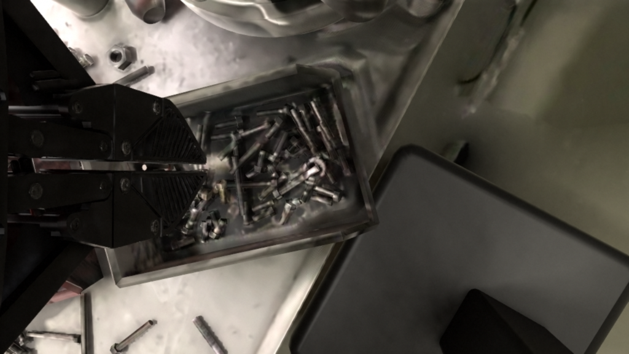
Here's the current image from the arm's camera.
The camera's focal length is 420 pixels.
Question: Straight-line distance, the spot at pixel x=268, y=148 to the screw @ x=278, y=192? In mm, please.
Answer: 30mm

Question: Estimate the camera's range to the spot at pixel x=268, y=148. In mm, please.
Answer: 270mm

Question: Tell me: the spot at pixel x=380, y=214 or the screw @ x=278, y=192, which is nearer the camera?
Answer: the screw @ x=278, y=192

